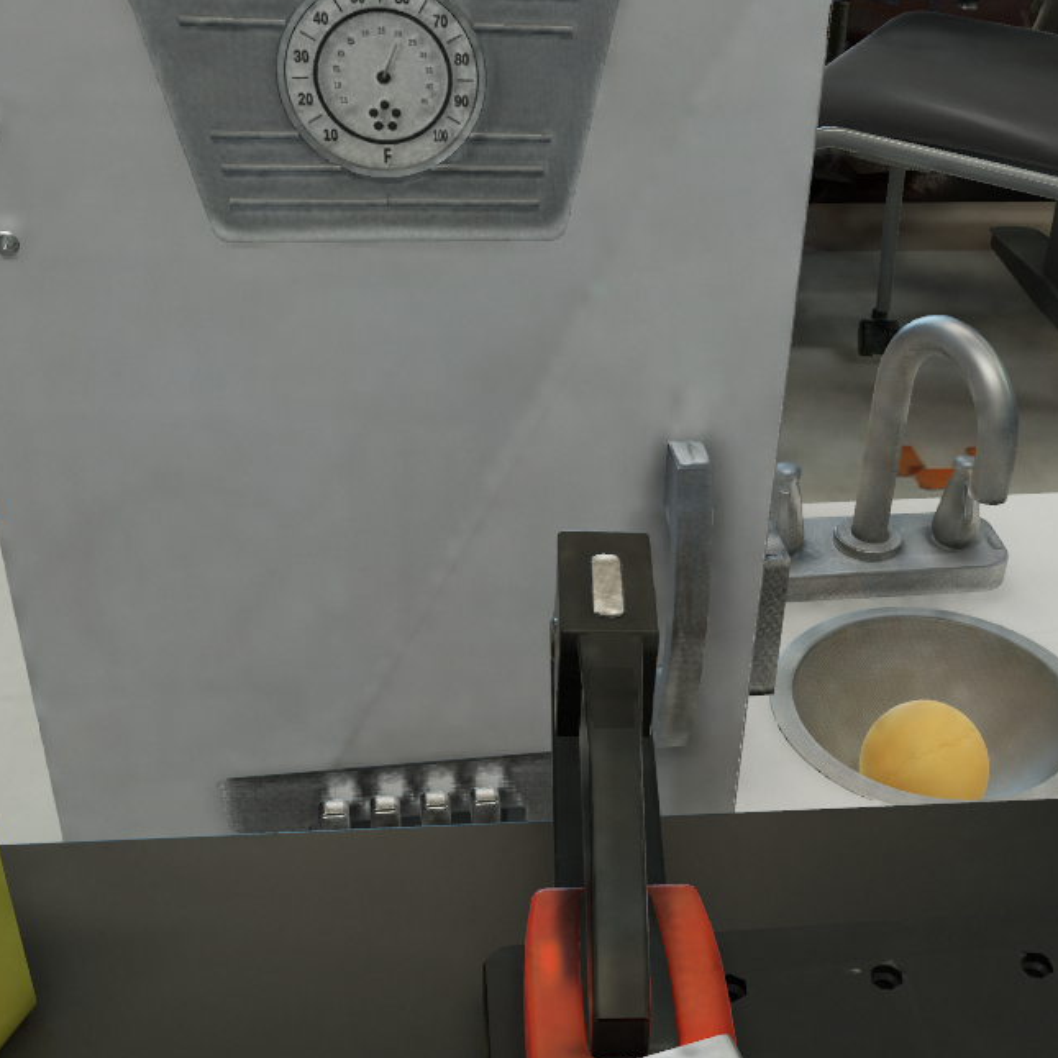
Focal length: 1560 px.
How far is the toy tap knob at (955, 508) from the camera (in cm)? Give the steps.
True size: about 5.1 cm
Edges: (955, 458), (955, 549)
Size in pixels = 549 - 458 = 91 px
Distance from the camera = focal length * true size / size in pixels = 1560 * 5.1 / 91 = 87.4 cm
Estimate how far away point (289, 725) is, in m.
0.560
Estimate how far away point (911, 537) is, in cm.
86.2
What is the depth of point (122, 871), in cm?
27.1
